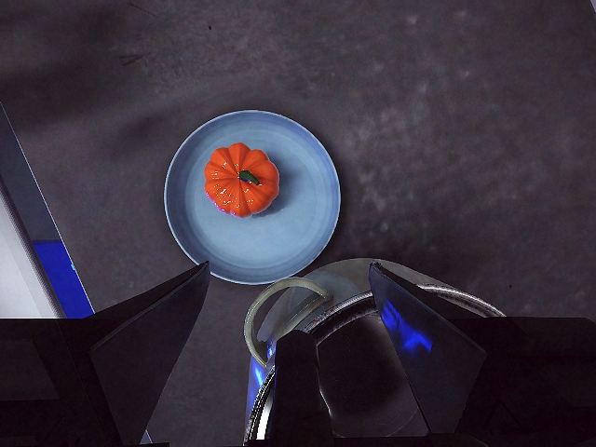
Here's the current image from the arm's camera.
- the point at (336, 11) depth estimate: 30.6 centimetres
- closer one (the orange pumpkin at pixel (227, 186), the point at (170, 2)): the orange pumpkin at pixel (227, 186)
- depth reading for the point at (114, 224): 27.6 centimetres
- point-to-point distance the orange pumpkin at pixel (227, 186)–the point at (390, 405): 28.4 centimetres
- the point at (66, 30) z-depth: 27.6 centimetres
